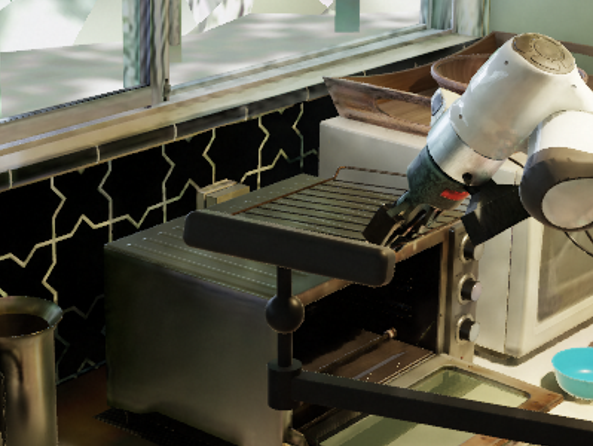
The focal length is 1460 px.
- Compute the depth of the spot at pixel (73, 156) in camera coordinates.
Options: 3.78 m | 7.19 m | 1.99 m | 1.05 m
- 1.99 m
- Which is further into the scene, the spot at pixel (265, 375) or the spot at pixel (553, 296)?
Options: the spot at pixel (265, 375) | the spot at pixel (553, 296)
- the spot at pixel (553, 296)
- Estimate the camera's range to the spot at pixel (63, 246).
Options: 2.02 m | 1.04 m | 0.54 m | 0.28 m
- 2.02 m
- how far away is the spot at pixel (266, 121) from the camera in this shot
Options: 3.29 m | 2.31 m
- 2.31 m
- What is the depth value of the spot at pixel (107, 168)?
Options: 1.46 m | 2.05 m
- 2.05 m
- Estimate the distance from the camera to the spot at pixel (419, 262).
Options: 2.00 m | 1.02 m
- 2.00 m
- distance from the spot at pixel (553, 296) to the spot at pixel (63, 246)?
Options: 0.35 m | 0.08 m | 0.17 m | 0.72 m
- 0.72 m
